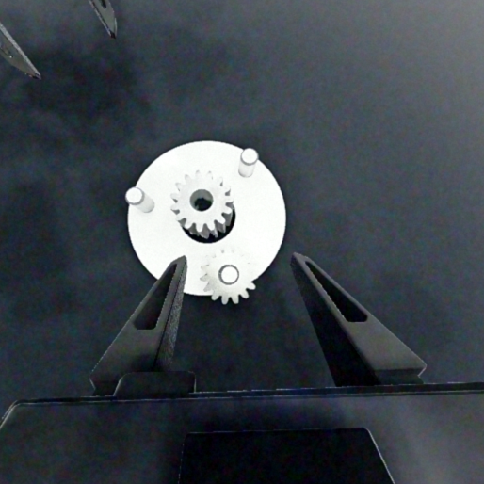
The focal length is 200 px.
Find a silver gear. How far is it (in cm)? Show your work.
Pixel: (192, 195)
Edges: (182, 225), (223, 179)
Span in pixels = sqrt((223 - 182)**2 + (225 - 179)**2) = 62 px
Physical span ~ 4.4 cm
Depth = focal length * physical span / span in pixels = 200 * 4.4 / 62 = 14.2 cm
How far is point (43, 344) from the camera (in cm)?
16.7
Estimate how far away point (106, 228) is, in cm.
17.9
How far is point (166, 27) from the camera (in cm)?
20.2
